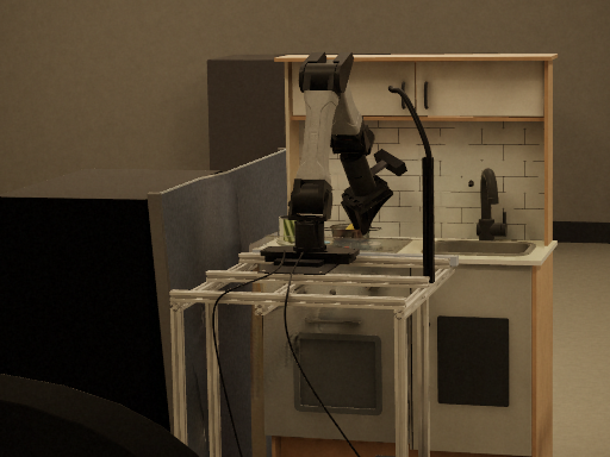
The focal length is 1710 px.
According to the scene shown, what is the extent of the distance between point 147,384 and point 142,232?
1.146ft

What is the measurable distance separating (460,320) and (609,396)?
1.607 meters

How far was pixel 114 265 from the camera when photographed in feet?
12.646

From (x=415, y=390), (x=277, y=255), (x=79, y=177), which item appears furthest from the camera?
(x=79, y=177)

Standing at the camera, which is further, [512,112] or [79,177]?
[79,177]

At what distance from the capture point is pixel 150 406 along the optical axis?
388.3cm

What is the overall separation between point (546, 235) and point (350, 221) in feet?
1.582

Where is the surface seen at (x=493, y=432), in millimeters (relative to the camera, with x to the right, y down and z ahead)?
(418, 453, 3797)

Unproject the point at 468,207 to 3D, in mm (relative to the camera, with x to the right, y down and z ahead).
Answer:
(383, -49, 4010)

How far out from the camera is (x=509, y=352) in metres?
3.760

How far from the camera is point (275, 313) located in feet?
12.758

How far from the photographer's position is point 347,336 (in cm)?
384.8

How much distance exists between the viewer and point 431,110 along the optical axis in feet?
12.910

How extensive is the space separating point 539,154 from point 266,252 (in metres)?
0.765

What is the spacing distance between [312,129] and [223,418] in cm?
87.8

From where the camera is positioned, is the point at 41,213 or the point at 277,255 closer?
the point at 277,255

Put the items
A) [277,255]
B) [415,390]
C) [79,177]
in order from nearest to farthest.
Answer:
[277,255] → [415,390] → [79,177]

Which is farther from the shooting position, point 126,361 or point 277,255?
point 126,361

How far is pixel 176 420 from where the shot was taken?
3325 mm

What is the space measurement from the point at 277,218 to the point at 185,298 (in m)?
1.343

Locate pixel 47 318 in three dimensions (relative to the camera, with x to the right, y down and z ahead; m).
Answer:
(-0.590, 0.206, 3.919)

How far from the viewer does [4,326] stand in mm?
3951

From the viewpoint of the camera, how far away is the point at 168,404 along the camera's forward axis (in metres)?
3.829
